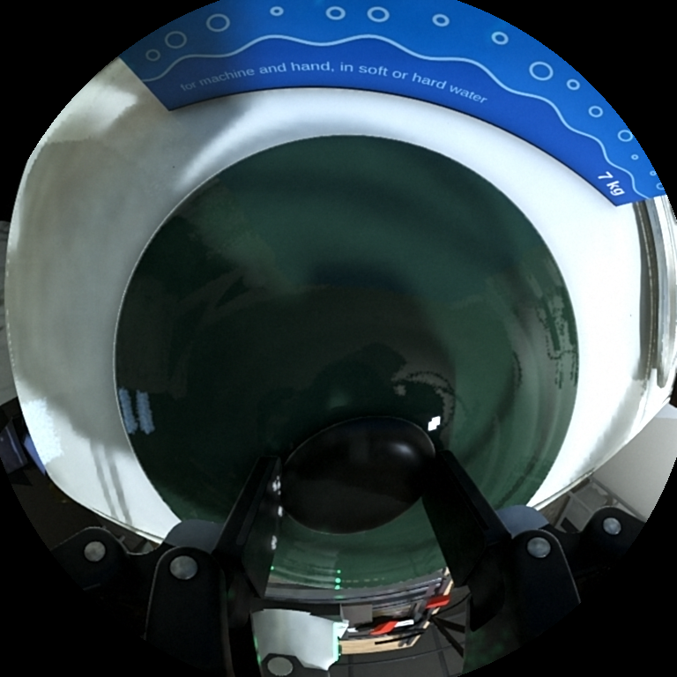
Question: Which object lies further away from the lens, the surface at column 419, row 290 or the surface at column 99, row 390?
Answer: Looks like the surface at column 99, row 390.

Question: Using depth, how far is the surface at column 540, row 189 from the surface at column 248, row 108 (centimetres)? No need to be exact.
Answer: 14cm

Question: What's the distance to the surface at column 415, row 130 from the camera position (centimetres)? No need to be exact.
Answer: The surface at column 415, row 130 sits about 7cm away.

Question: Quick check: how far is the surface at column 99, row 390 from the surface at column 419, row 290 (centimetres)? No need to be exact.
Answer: Around 16cm.

